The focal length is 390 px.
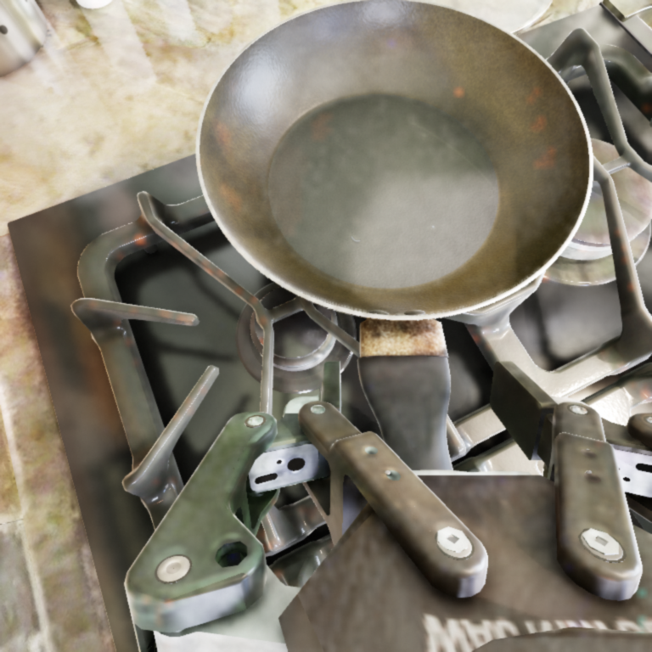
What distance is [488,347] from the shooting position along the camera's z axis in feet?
0.789

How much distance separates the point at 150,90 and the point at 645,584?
0.428m

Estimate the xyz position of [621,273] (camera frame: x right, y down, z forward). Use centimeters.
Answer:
(17.4, -3.1, 23.0)

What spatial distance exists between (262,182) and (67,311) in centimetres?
16.7

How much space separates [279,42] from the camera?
0.230m

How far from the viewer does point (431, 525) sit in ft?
0.238

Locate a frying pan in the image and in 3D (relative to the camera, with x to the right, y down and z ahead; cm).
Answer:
[413,222], at (5.1, -6.1, 22.9)

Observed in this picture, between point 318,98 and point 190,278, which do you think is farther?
point 190,278

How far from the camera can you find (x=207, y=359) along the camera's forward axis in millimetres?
263

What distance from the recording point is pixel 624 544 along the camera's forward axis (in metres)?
0.068

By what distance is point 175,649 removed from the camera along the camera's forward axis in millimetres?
67

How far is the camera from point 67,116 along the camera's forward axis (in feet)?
1.100

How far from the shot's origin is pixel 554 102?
0.709 ft

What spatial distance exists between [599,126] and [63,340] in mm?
447

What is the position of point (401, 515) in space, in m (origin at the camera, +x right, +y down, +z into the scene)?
(0.015, 0.036, 0.075)

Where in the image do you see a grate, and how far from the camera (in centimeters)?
(128,368), 23.6 centimeters

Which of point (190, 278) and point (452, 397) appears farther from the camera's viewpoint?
point (190, 278)

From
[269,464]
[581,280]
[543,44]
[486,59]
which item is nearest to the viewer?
[269,464]

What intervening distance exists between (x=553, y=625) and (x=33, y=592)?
0.282 metres
